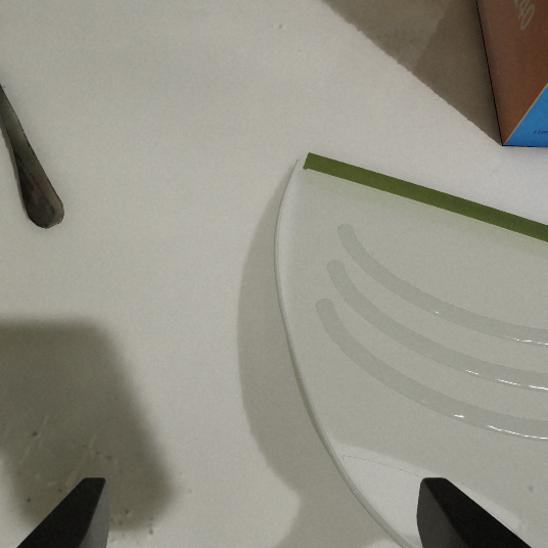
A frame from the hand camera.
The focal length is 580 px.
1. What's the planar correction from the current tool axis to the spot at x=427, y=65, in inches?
Move 4.7 in right and 2.6 in up.
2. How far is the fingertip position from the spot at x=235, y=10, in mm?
It measures 327 mm.
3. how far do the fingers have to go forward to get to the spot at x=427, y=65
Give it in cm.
28.4 cm more.
